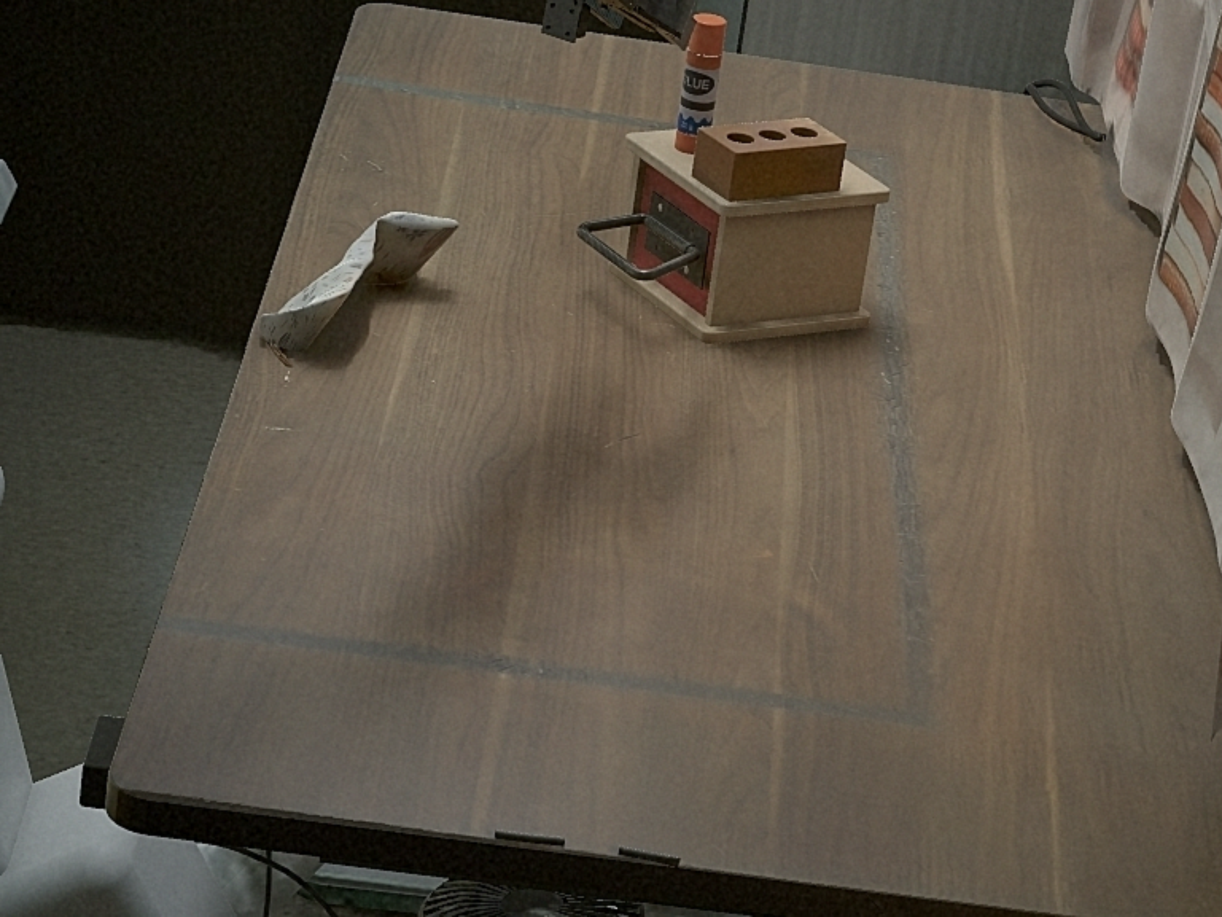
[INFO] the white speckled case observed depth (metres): 3.2
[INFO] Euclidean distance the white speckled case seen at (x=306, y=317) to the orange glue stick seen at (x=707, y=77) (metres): 0.4
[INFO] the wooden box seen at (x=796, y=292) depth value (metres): 3.4
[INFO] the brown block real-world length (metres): 0.1
